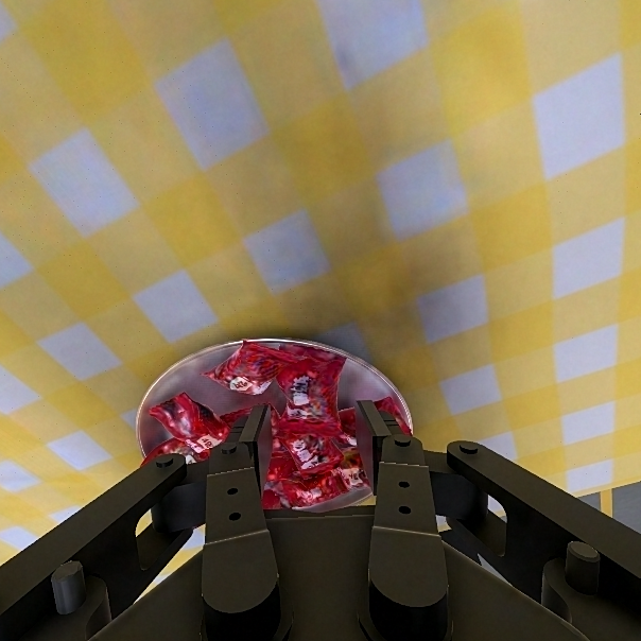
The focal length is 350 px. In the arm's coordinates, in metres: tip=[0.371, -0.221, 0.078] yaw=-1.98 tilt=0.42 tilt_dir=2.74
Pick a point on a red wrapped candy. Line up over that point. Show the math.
Red wrapped candy: at (184, 413)
Going straight down, the gripper lands at: (312, 409)
Error right in the picture: about -0.059 m
Error up in the picture: about 0.001 m
Picture right, in the arm's axes = (cos(yaw), sin(yaw)) = (cos(-1.98), sin(-1.98)) = (-0.398, -0.917)
Picture up, in the arm's axes = (-sin(yaw), cos(yaw)) = (0.917, -0.398)
Move = error right * picture right + error up * picture up = -0.059 * (-0.398, -0.917) + 0.001 * (0.917, -0.398) = (0.024, 0.054) m
Target = tip + move = (0.371, -0.221) + (0.024, 0.054) = (0.395, -0.167) m
Length of the move = sqrt(0.024^2 + 0.054^2) = 0.059 m
Already lined up (within 0.02 m)? 0.059 >= 0.02, so no
